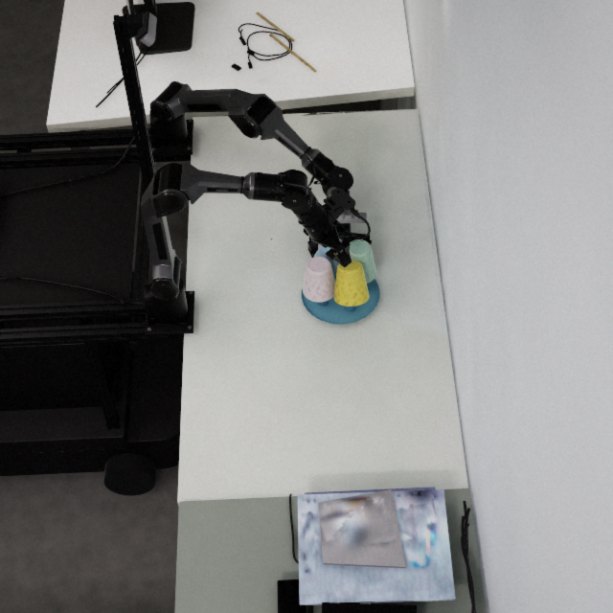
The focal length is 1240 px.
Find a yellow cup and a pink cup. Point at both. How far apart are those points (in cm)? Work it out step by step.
Yellow cup: at (350, 281), depth ≈ 278.6 cm
Pink cup: at (319, 273), depth ≈ 278.9 cm
Difference in the image plane ≈ 7.1 cm
Depth difference = 278.9 - 278.6 = 0.3 cm
Distance = √(difference in the image plane² + depth difference²) = √(7.1² + 0.3²) = 7.1 cm
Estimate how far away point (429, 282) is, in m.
2.942
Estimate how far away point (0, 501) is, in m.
3.466
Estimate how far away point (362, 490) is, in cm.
249.1
